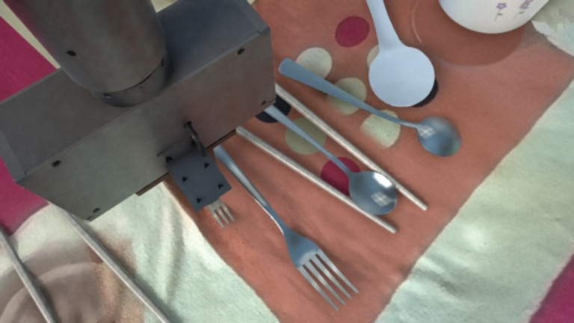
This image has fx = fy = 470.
<question>How far is the small steel fork at pixel (214, 204) from me, looking through this camera in cm? A rough figure will do. Spell it out.</question>
<answer>Thirty-nine centimetres</answer>
<question>What's the distance to the white spoon at pixel (392, 69) from the camera position in cm? A rough figure will do. Spell it out.</question>
<answer>Forty-three centimetres</answer>
<question>How far off is point (119, 7) from whoever took this picture in cm? A rough figure will do. Spell it out.</question>
<answer>Seventeen centimetres</answer>
<question>please estimate depth for the steel spoon at pixel (434, 131)
Give it in cm. A rough figure will do. Spell it out.</question>
<answer>Forty centimetres</answer>
<question>Give me the depth of the chopstick at pixel (147, 300). Give it in cm. A rough figure will do. Spell it out.</question>
<answer>Thirty-six centimetres</answer>
<question>Along the viewing direction, how far away is point (131, 72) in cm? A rough figure will do. Spell it out.</question>
<answer>Twenty centimetres</answer>
<question>What's the straight distance from the small steel fork at pixel (214, 204) over to the steel spoon at pixel (434, 131) in cm? A rough figure will do. Spell it out.</question>
<answer>Twenty centimetres</answer>
<question>How long would a straight line from the white spoon at pixel (392, 69) to point (192, 87) be in cm? A rough figure will do. Spell it out.</question>
<answer>Twenty-four centimetres</answer>
